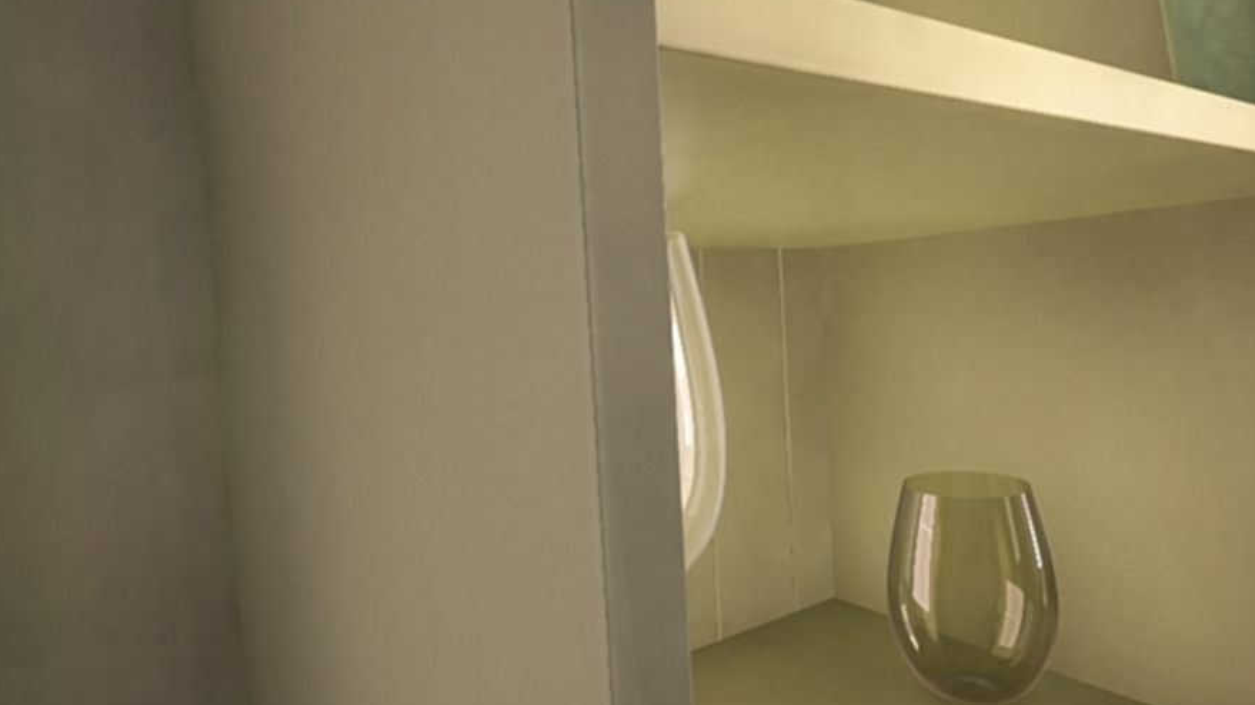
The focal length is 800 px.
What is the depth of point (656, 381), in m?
0.096
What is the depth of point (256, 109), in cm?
22.9
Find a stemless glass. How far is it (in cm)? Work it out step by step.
Pixel: (978, 548)
Endpoints: (973, 470), (973, 704)
Size in the image = 704 - 470 = 234 px
Real size: about 11.6 cm
Depth = focal length * real size / size in the image = 800 * 11.6 / 234 = 39.7 cm
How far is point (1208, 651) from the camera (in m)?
0.359
